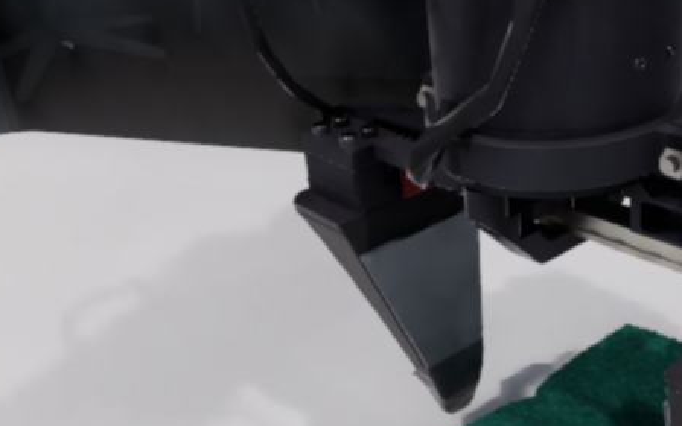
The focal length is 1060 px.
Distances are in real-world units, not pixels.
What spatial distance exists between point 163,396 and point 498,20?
0.782 ft

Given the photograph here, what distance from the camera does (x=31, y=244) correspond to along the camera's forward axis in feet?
1.76

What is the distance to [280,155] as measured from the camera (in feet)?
1.97

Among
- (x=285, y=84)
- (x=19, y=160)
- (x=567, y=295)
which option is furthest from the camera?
(x=19, y=160)

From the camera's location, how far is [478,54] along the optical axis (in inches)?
8.89

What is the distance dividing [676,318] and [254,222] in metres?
0.21

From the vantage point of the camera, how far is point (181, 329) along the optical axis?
1.467 feet

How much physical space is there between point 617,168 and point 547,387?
4.90 inches

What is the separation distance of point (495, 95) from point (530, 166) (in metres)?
0.03

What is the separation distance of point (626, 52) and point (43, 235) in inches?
15.40

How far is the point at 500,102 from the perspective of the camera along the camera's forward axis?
0.661ft

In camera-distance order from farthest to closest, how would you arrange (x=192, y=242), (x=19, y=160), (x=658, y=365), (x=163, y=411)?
(x=19, y=160) → (x=192, y=242) → (x=163, y=411) → (x=658, y=365)

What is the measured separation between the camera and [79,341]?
0.45 metres

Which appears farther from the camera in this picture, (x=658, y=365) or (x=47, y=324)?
(x=47, y=324)

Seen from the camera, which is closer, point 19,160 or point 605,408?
point 605,408

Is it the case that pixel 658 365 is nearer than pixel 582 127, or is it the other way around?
pixel 582 127

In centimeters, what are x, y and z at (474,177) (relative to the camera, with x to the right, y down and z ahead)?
(3.0, -0.8, 23.7)

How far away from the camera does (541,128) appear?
0.23 meters

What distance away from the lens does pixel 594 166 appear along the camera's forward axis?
0.23m

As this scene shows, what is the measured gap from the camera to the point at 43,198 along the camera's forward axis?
0.59m

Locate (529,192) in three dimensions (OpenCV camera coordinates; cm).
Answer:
(4.2, -0.5, 23.3)

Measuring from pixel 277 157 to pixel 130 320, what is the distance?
0.17m

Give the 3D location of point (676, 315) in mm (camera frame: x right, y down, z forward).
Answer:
(132, 40, 410)
